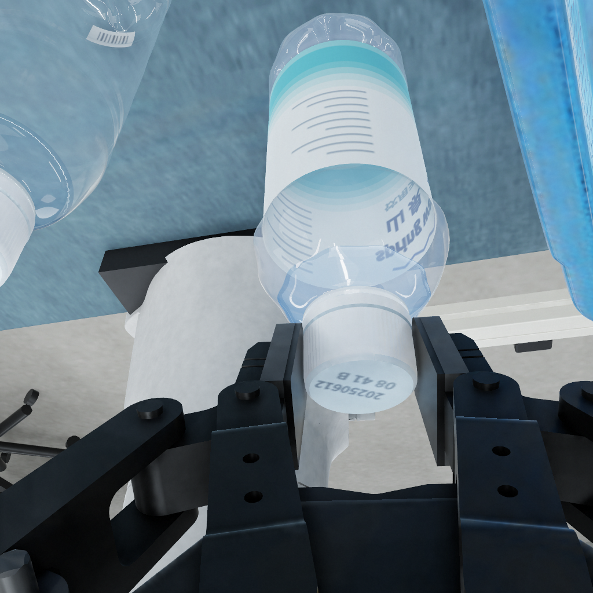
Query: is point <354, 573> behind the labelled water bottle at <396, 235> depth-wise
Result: No.
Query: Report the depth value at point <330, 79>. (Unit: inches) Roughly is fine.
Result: 8
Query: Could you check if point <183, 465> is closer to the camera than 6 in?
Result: Yes.
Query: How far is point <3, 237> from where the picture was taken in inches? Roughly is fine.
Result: 6
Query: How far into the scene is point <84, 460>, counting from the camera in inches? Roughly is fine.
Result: 4
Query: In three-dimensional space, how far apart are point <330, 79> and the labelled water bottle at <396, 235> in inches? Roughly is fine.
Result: 3
